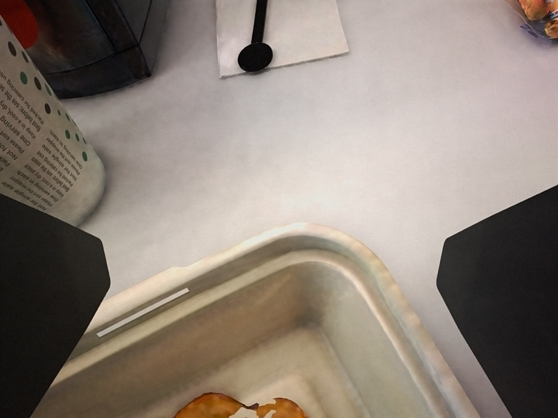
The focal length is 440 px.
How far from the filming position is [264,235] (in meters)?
0.145

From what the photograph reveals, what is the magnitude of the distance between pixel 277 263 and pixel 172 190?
0.109 metres

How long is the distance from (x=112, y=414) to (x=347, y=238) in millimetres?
114

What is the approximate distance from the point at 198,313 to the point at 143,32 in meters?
0.189

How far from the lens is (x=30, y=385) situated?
65 mm

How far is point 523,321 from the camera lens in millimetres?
61

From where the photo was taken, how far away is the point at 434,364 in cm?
13.0

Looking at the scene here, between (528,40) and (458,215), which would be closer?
(458,215)

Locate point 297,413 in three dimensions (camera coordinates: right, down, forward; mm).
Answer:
(7, 77, 164)

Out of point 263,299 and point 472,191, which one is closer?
point 263,299

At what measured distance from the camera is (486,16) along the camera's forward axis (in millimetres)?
260

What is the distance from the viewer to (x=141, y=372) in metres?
0.160

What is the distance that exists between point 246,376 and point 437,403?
0.246ft

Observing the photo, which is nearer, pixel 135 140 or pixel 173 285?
pixel 173 285

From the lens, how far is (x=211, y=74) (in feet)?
0.896

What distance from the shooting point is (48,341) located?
69mm

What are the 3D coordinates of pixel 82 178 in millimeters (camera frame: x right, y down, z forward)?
(-100, -16, 222)
